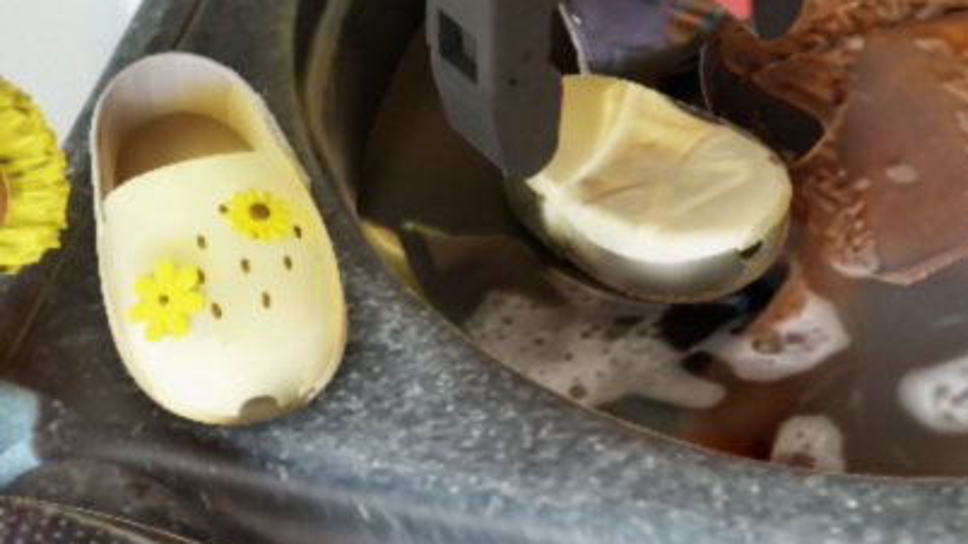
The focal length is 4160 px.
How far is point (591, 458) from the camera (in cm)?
150.2
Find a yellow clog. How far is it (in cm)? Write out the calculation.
Position in the image: (203, 174)
Endpoints: (99, 262), (317, 212)
Size in pixels = sqrt((317 - 99)^2 + (262 - 212)^2) = 224 px
Actual size: about 8.2 cm
Depth = focal length * actual size / size in pixels = 4160 * 8.2 / 224 = 152.3 cm
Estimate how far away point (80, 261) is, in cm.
156.8
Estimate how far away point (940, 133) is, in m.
1.73
